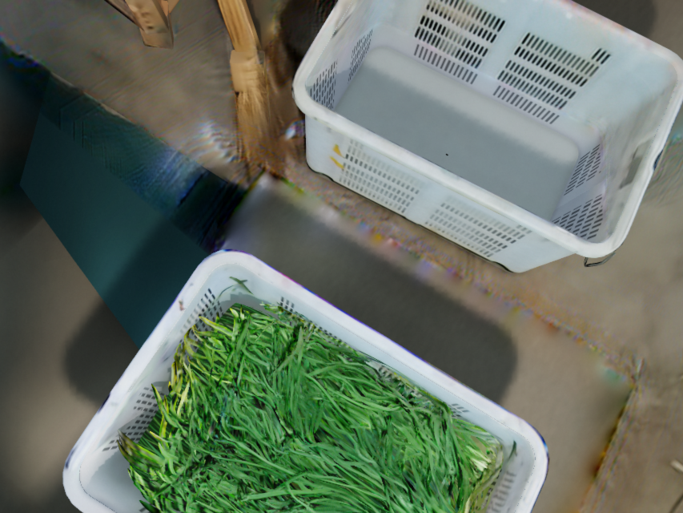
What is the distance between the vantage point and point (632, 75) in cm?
139.4

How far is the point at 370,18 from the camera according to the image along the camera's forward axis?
1.480m

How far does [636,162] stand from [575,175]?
30.5 cm

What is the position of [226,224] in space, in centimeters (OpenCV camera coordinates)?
(-26.8, -7.5, 151.3)

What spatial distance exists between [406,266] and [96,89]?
33.61 inches

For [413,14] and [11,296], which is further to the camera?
[413,14]

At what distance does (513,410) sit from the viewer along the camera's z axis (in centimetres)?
148.6

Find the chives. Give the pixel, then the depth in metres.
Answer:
(276,384), 1.187 metres

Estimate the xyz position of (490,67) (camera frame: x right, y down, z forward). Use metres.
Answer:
(0.353, -0.447, 1.558)

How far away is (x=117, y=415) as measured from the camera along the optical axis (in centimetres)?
105.8

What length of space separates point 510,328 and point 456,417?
34.4 centimetres

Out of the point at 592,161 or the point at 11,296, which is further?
the point at 592,161

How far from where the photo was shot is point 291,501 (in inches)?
42.77

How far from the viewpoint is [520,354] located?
4.980 feet

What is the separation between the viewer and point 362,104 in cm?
161.2

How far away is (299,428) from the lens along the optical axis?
3.689ft

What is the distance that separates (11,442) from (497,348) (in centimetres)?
107.8

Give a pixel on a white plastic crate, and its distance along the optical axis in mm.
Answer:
(532, 143), 1640 mm

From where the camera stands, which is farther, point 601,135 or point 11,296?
point 601,135
